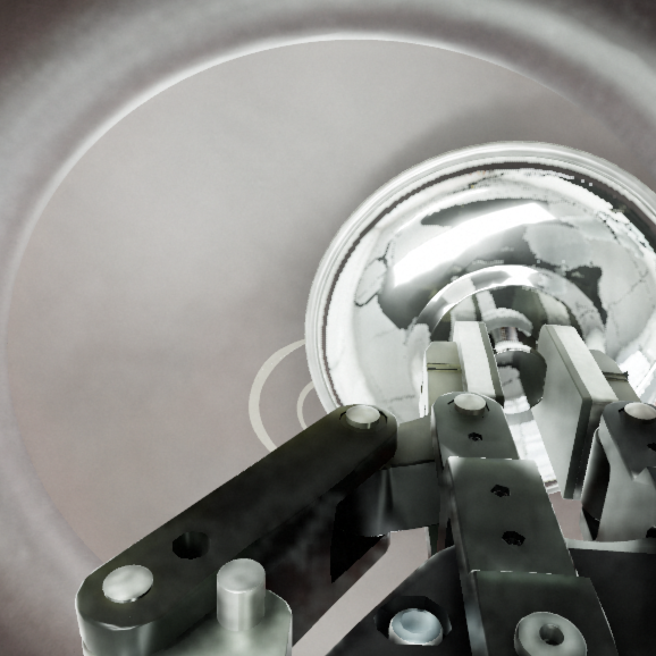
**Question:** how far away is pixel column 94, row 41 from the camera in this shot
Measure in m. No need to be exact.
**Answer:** 0.19 m

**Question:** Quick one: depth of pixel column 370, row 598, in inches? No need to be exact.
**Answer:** 10 in

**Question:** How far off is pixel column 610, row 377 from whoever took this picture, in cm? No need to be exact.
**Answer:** 15 cm

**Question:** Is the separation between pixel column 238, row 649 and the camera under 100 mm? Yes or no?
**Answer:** Yes

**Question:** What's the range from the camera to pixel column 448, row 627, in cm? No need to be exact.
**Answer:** 8 cm

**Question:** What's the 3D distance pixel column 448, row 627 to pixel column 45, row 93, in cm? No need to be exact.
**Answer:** 17 cm

